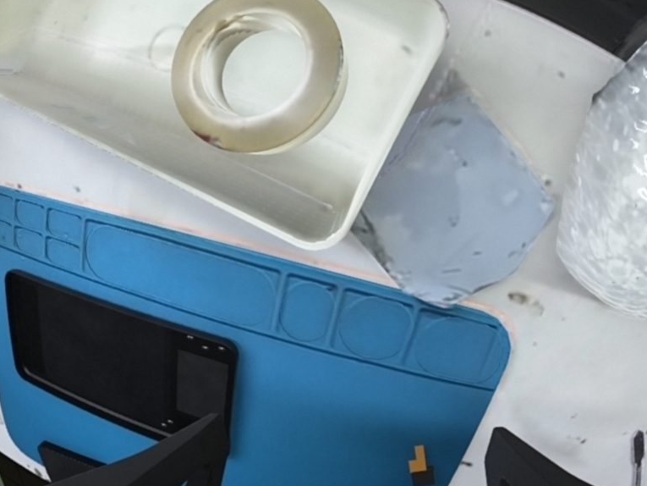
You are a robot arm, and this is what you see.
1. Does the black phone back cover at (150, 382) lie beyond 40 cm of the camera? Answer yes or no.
no
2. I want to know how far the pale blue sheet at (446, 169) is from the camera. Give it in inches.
It's about 5.7 in away.
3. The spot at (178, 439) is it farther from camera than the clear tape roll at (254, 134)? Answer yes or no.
no
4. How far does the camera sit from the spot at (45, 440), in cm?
Maybe 21.0 cm.
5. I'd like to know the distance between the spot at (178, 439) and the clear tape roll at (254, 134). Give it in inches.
About 3.8 in.
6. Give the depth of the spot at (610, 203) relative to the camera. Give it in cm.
Looks like 9.7 cm.
